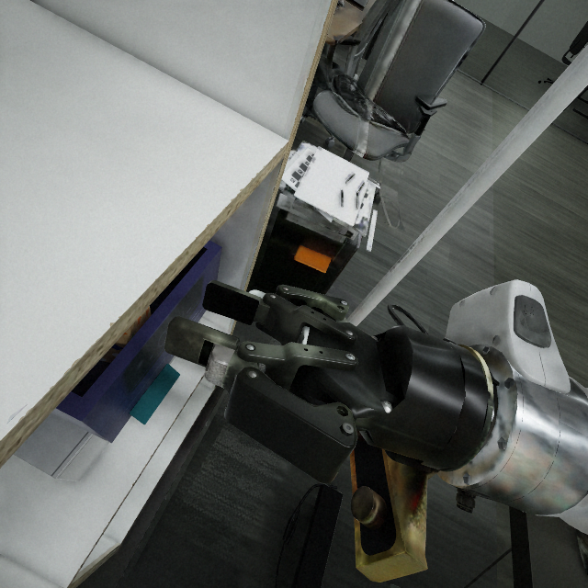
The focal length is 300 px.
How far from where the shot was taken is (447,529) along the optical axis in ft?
3.744

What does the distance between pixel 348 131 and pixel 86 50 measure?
156.8 cm

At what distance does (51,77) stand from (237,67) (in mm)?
99

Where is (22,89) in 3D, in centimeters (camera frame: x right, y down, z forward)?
(-13.6, -10.2, 15.2)

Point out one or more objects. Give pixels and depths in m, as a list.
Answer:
- office chair (420,73): 1.613 m

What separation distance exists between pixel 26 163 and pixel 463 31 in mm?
2012

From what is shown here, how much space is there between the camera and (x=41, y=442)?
0.259m

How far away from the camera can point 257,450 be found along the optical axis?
3.574 feet

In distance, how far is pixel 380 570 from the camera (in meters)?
0.177

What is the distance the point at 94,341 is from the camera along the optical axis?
10.0cm

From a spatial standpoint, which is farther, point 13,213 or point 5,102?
point 5,102

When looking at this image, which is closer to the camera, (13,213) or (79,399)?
(13,213)

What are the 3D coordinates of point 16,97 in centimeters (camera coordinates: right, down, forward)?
(-13.5, -9.6, 14.8)

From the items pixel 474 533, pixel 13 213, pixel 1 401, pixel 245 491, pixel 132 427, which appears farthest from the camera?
pixel 474 533

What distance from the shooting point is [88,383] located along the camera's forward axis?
11.32 inches

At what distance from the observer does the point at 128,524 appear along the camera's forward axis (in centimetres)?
52.0

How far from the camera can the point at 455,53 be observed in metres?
1.503

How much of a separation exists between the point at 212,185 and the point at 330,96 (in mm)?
1875
